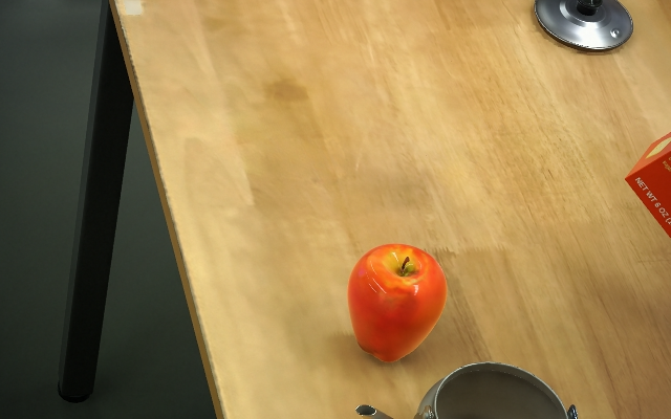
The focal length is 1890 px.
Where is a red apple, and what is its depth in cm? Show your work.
Location: (412, 281)
Opposite edges: (366, 352), (418, 248)
Size in pixels = sqrt((418 - 366)**2 + (352 - 248)**2) = 116 px
Physical size ~ 8.9 cm
Depth = focal length * physical size / size in pixels = 1890 * 8.9 / 116 = 145.0 cm
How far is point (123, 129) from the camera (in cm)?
203.0
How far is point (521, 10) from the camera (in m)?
1.777
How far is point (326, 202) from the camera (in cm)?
154.5
